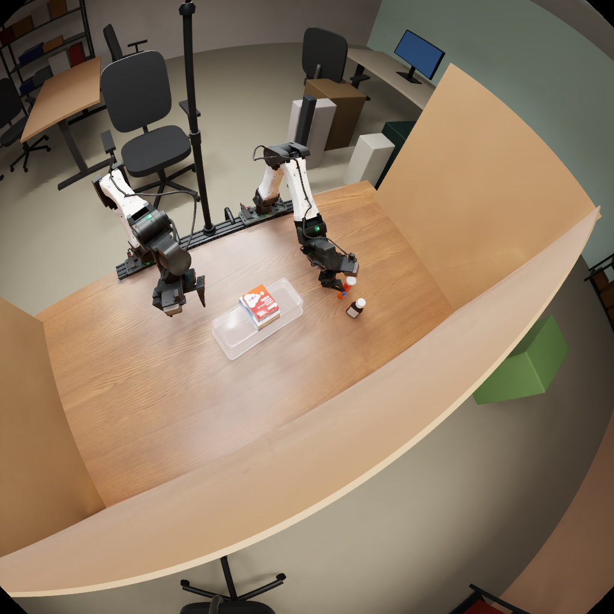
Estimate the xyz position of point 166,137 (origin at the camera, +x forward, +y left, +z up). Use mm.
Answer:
(1624, 1001, 1215)

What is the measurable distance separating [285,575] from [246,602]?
0.483 metres

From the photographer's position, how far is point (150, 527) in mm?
221

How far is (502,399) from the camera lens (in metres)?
1.540

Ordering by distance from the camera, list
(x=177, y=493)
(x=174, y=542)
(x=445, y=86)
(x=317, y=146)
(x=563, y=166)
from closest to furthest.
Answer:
(x=174, y=542)
(x=177, y=493)
(x=563, y=166)
(x=445, y=86)
(x=317, y=146)

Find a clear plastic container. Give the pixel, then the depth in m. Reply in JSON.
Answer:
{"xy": [233, 334], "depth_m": 0.860}

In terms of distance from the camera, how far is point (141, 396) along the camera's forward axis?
81.8cm

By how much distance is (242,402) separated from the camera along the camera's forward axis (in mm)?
879

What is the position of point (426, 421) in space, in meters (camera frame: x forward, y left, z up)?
(0.182, -0.086, -0.083)

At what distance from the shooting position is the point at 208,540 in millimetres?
143

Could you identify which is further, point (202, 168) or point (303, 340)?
point (303, 340)

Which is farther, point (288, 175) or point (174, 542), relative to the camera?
point (288, 175)

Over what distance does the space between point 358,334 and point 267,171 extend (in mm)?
656

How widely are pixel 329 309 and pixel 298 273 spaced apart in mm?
183

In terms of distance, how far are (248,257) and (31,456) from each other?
102.5 cm

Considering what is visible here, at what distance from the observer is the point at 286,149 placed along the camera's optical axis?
0.749 metres

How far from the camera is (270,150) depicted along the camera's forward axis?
2.381 ft

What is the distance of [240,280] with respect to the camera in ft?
3.394
